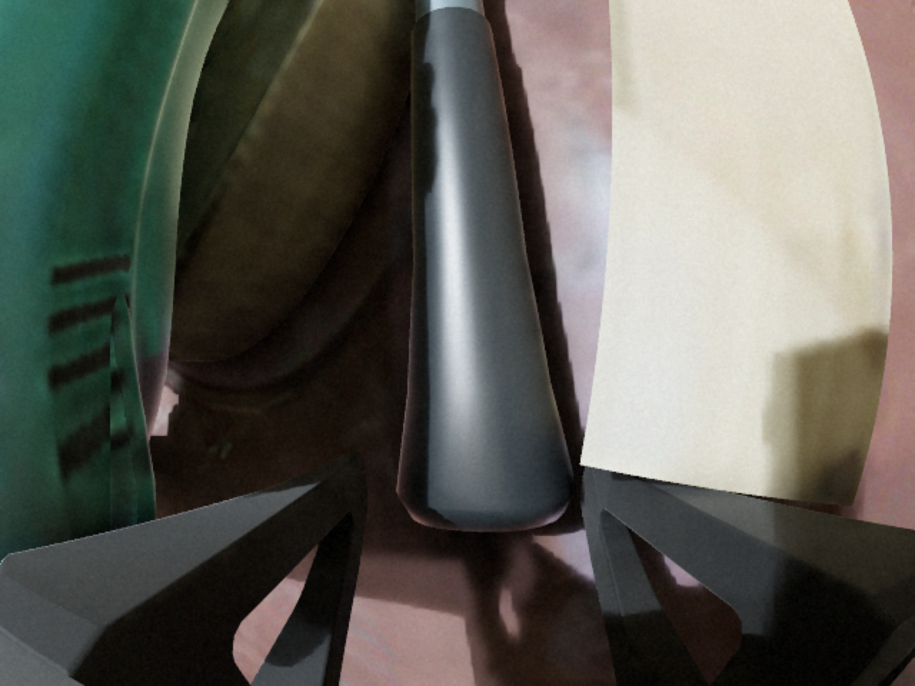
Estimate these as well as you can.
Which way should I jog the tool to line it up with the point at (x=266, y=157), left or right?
Left.
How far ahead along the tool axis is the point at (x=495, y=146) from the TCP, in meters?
0.022 m.
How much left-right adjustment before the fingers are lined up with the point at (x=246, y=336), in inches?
Left 2.9 in.
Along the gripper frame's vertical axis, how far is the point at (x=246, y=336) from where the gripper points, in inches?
Up 0.8 in.
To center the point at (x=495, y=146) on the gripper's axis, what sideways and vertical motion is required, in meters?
Right 0.005 m and up 0.073 m.
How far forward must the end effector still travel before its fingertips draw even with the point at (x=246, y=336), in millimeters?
47 mm.
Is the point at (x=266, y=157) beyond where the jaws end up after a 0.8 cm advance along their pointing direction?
Yes.
